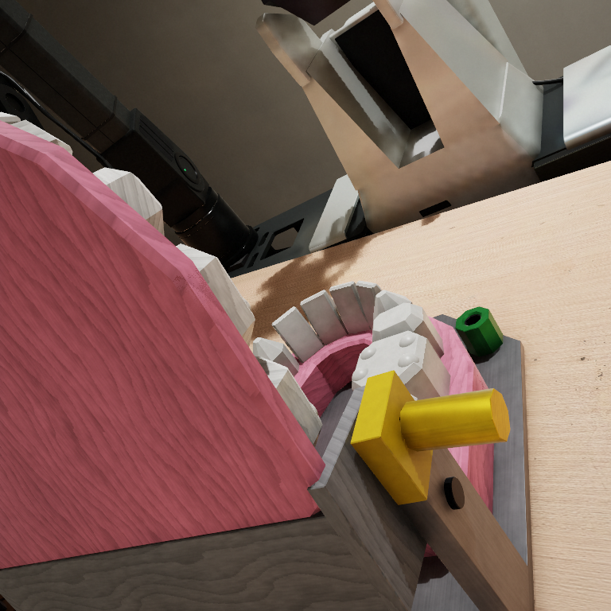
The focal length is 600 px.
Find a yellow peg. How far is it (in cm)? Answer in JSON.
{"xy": [422, 428], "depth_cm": 17.2}
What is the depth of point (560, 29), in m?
1.459
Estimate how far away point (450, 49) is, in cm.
53.1
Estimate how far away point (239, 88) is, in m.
1.999
